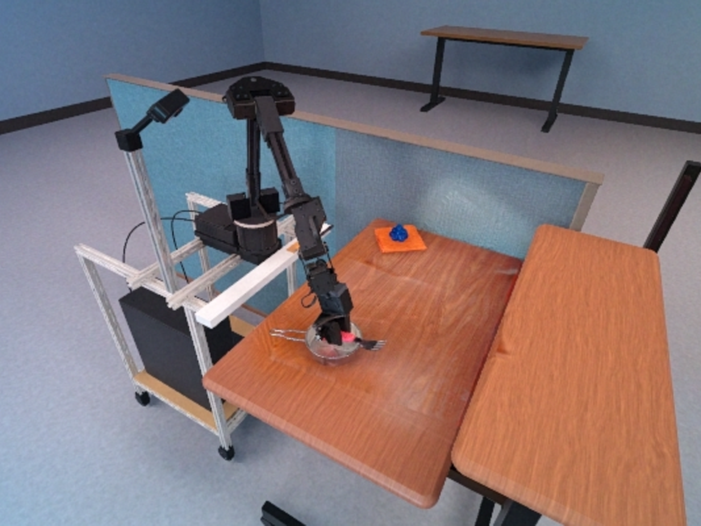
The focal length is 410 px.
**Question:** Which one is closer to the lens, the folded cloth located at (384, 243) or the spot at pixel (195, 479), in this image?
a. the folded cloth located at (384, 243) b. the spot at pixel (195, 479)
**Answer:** a. the folded cloth located at (384, 243)

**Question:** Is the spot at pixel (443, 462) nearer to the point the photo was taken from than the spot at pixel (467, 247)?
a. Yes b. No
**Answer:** a. Yes

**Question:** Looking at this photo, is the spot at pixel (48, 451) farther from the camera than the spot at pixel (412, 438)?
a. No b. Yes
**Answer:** b. Yes

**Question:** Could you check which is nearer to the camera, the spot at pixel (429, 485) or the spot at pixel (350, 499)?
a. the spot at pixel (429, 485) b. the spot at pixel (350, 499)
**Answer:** a. the spot at pixel (429, 485)

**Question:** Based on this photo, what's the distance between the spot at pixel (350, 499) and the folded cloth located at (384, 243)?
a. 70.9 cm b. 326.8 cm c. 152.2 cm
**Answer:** a. 70.9 cm

